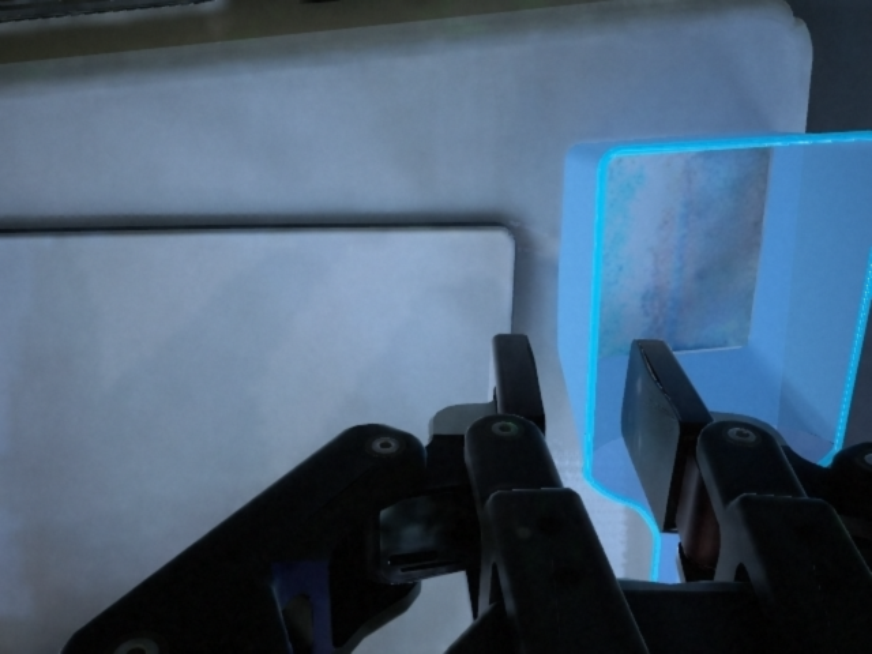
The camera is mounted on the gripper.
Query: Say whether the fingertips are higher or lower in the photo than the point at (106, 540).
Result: Higher.
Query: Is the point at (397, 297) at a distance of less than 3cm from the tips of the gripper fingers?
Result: No.
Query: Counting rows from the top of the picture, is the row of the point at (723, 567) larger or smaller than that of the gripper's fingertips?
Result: Larger.
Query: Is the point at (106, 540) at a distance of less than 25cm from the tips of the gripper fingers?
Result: Yes.
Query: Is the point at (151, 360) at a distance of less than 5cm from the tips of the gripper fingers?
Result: No.
